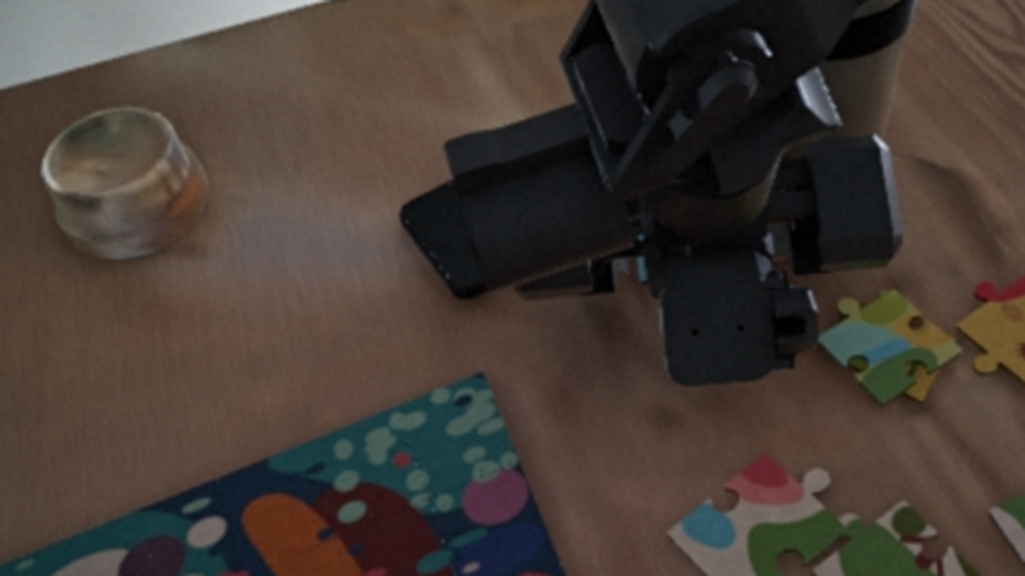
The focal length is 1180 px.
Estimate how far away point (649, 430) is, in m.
0.59
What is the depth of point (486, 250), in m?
0.44
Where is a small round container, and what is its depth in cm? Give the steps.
Location: (106, 210)
Edges: (55, 216), (190, 148)
Size in the image = √((190 − 55)² + (216 − 148)²) = 151 px
True size ≈ 8.5 cm
Distance from the camera = focal length × true size ÷ size in the image = 1180 × 8.5 ÷ 151 = 66.4 cm
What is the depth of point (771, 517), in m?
0.55
